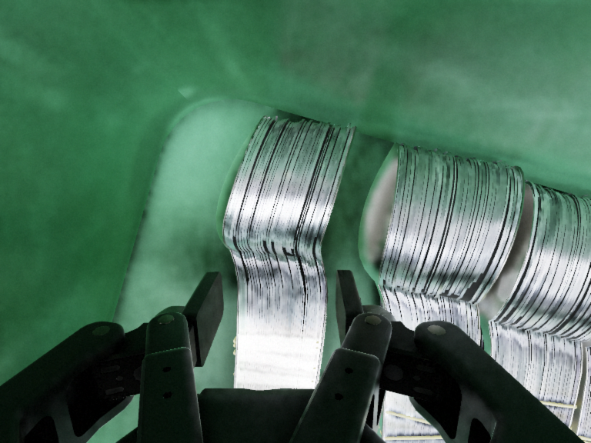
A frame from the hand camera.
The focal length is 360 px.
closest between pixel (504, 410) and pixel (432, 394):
pixel (504, 410)
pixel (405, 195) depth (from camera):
0.143 m
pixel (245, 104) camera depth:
0.185 m
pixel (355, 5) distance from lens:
0.086 m
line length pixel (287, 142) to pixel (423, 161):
0.056 m
